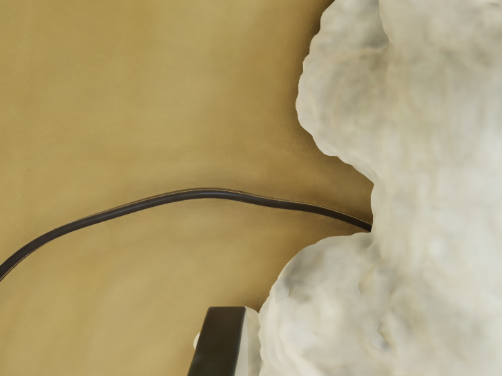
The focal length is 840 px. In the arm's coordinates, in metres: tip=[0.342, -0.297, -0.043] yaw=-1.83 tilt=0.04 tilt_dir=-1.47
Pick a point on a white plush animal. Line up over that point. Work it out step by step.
White plush animal: pixel (494, 317)
Going straight down, the gripper lands at: (436, 277)
Error right in the image ≈ 0.013 m
Error up in the image ≈ -0.008 m
Image right, in the arm's axes = (cos(yaw), sin(yaw)) = (cos(-1.83), sin(-1.83)) = (-0.256, -0.967)
Image up, in the arm's axes = (-sin(yaw), cos(yaw)) = (0.967, -0.256)
Move = error right × image right + error up × image up = 0.013 × (-0.256, -0.967) + (-0.008) × (0.967, -0.256) = (-0.011, -0.011) m
Target = tip + move = (0.342, -0.297) + (-0.011, -0.011) = (0.331, -0.308) m
Length of the move = √((-0.011)² + (-0.011)²) = 0.016 m
Lined up already (within 0.02 m)? 0.016 < 0.02, so yes
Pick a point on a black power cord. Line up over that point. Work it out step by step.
Black power cord: pixel (125, 210)
Going straight down, the gripper lands at: (436, 277)
Error right in the image ≈ -0.080 m
Error up in the image ≈ 0.004 m
Image right, in the arm's axes = (cos(yaw), sin(yaw)) = (cos(-1.83), sin(-1.83)) = (-0.256, -0.967)
Image up, in the arm's axes = (-sin(yaw), cos(yaw)) = (0.967, -0.256)
Move = error right × image right + error up × image up = -0.080 × (-0.256, -0.967) + 0.004 × (0.967, -0.256) = (0.024, 0.076) m
Target = tip + move = (0.342, -0.297) + (0.024, 0.076) = (0.366, -0.221) m
Length of the move = √(0.024² + 0.076²) = 0.080 m
Lined up already (within 0.02 m)? 0.080 ≥ 0.02, so no
